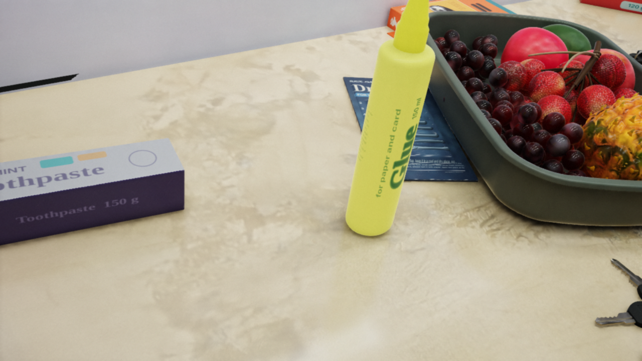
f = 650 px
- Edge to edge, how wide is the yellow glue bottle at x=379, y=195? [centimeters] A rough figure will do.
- About 4 cm.
